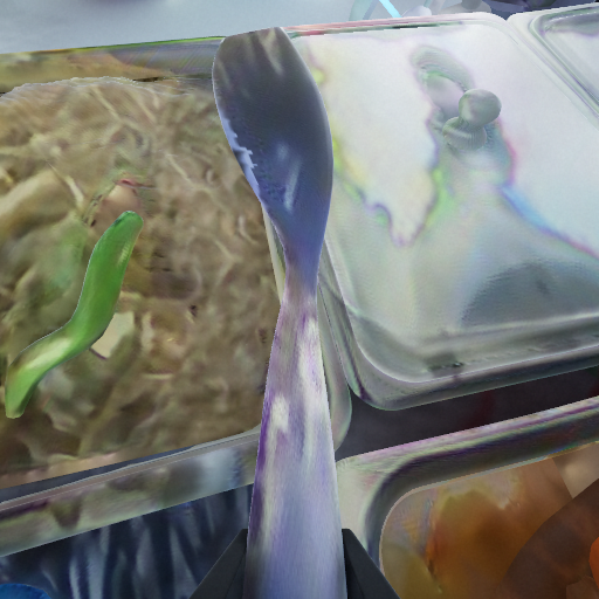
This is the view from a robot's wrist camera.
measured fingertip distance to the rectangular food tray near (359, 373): 0.085 metres
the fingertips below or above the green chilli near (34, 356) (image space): below
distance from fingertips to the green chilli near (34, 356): 0.139 metres
